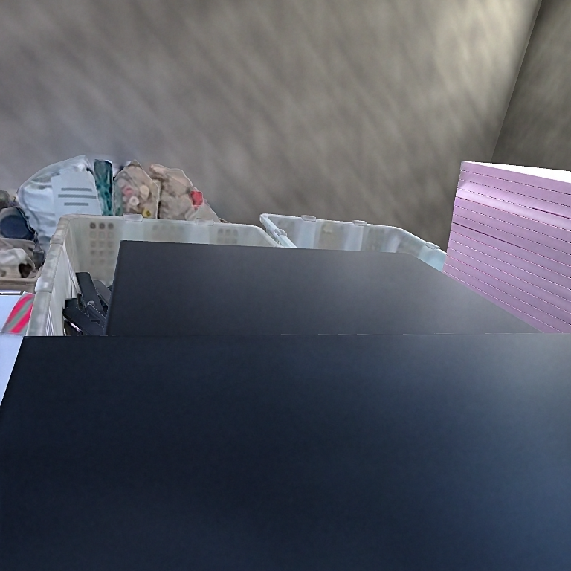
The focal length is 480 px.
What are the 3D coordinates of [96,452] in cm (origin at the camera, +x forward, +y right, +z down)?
(9.6, -3.8, 3.4)

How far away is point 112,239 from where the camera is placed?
0.836 meters

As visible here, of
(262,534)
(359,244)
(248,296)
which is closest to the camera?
(262,534)

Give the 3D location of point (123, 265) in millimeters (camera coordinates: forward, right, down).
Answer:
(259, -88, -11)

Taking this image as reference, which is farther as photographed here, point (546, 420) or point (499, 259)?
point (499, 259)

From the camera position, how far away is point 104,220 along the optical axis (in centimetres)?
82.5

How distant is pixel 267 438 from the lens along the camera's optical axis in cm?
10.9

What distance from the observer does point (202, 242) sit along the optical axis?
0.894 meters

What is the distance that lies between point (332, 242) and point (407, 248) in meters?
0.168

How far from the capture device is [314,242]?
1.081 meters

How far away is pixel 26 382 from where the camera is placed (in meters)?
0.112

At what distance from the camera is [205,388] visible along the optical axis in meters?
0.122

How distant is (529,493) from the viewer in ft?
0.353

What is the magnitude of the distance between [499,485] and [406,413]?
28mm

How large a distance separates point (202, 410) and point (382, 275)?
0.673 ft

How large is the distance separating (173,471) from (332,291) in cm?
17.5

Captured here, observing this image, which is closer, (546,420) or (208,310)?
(546,420)
